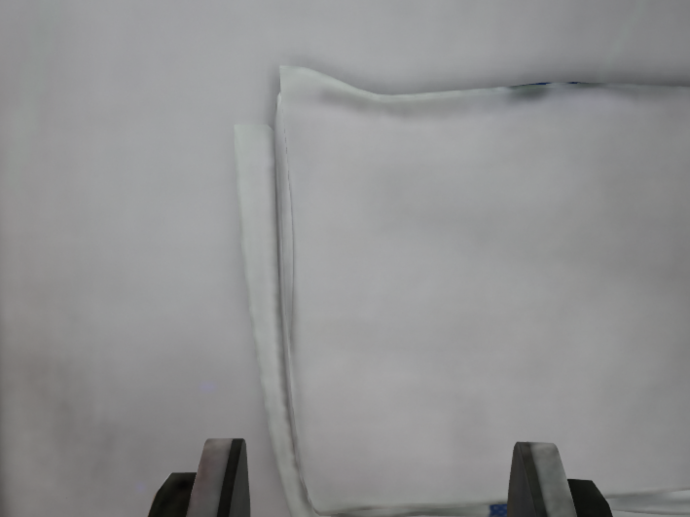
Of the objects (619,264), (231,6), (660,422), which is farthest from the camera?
(660,422)

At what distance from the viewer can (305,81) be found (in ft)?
0.69

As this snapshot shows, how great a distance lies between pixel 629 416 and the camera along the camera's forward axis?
0.843 ft

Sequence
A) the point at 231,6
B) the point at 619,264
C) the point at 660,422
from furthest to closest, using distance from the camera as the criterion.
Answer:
the point at 660,422 → the point at 619,264 → the point at 231,6

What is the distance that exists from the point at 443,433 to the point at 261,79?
4.87 inches

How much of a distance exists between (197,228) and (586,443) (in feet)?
0.46

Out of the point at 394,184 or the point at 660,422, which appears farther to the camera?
the point at 660,422

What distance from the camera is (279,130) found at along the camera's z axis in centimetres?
21.7

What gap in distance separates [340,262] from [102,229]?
0.225ft

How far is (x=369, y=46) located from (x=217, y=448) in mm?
118

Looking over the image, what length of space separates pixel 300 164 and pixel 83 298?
8.0 centimetres

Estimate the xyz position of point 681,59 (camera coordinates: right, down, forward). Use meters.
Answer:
(0.087, -0.052, 0.213)

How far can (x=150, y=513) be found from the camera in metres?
0.13

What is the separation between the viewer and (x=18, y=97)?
0.713ft

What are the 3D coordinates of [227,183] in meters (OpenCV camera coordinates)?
(-0.033, -0.021, 0.228)

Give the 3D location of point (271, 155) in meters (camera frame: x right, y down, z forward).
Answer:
(-0.020, -0.028, 0.222)

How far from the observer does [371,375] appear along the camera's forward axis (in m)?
0.25

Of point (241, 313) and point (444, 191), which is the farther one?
point (241, 313)

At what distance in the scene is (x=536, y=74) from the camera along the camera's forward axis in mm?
215

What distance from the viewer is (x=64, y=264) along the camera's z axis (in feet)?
0.79

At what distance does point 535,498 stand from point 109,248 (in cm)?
15.4

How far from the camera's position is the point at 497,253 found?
23.2 cm

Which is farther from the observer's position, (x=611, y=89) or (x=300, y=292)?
(x=300, y=292)
